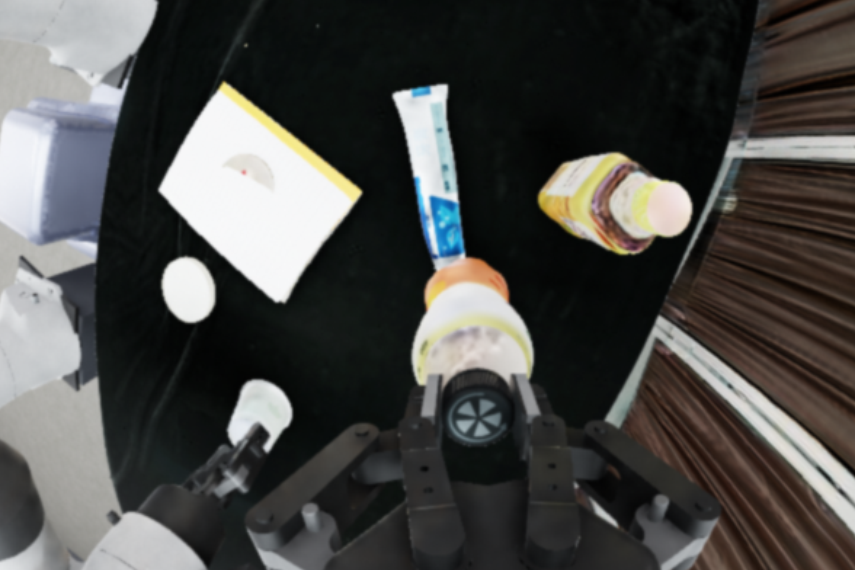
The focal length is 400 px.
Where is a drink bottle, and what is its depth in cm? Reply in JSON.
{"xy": [482, 329], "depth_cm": 18.9}
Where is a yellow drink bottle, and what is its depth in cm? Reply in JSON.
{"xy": [575, 201], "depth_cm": 25.6}
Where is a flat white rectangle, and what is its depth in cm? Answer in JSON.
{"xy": [253, 246], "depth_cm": 37.4}
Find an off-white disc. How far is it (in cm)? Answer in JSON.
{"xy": [182, 284], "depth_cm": 39.3}
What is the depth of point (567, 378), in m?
0.428
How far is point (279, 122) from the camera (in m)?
0.356
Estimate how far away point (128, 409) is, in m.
0.461
